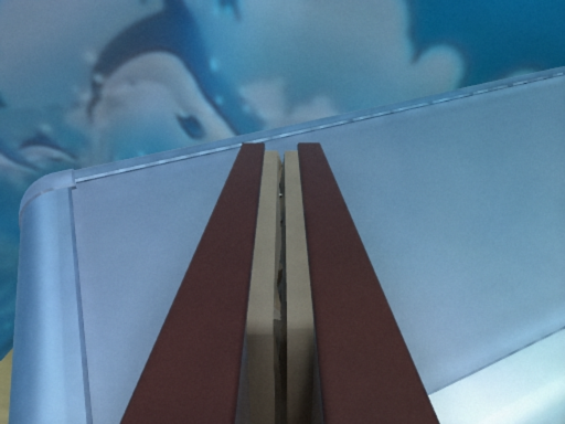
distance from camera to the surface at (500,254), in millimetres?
About 79 mm.

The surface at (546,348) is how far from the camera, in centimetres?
About 6.2 cm.

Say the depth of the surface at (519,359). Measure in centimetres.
About 6.1 cm.

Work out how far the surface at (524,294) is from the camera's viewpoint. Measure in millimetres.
About 72 mm.

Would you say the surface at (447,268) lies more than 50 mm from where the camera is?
Yes.

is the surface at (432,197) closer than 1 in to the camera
No.

